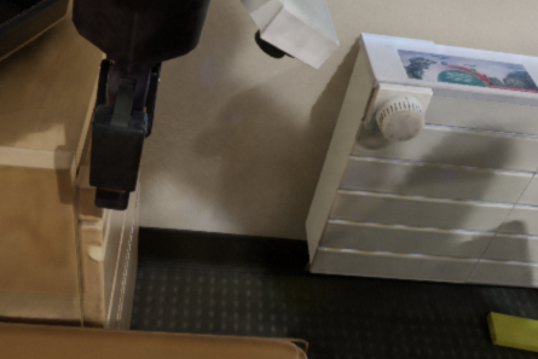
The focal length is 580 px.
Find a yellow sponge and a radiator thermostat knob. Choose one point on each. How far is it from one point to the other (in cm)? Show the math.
Yellow sponge: at (501, 331), depth ≈ 122.6 cm
Radiator thermostat knob: at (403, 122), depth ≈ 78.5 cm
Gap across the image ≈ 52.9 cm
Depth gap = 122.6 − 78.5 = 44.1 cm
Straight-line distance = √(gap across the image² + depth gap²) = √(52.9² + 44.1²) = 68.9 cm
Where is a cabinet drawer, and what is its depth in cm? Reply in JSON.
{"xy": [93, 238], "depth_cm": 45.8}
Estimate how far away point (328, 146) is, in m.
1.040
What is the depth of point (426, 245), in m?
1.035
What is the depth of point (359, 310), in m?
1.237
